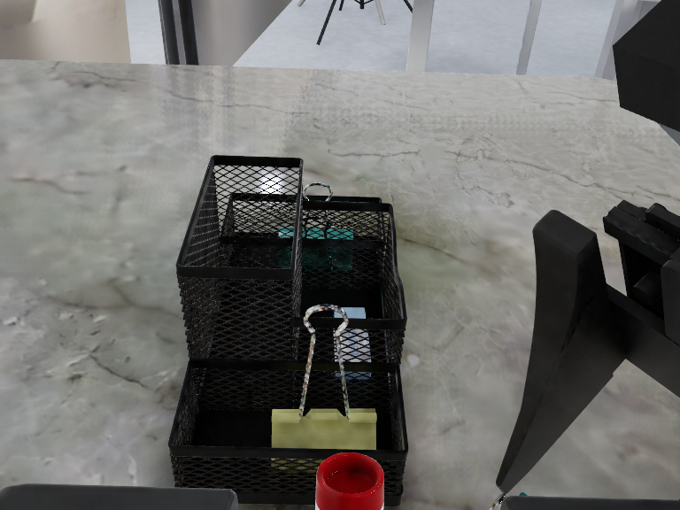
Input: Depth of the spot at pixel (647, 338) from the viewer? [millimetres]
Output: Estimated at 246 mm.
Input: Depth of the black mesh desk organizer at (263, 326) from the viewer? [millimetres]
Output: Estimated at 386 mm.
Input: Depth of the spot at pixel (109, 444) from the viewer? [millimetres]
Output: Estimated at 318 mm.
Input: Depth of the spot at pixel (142, 278) from the viewer? [millimetres]
Output: Estimated at 422 mm.
Input: Depth of the spot at pixel (496, 436) from the viewer? [millimetres]
Output: Estimated at 332 mm.
Input: Depth of the spot at pixel (111, 55) from the viewer? [millimetres]
Output: Estimated at 1006 mm.
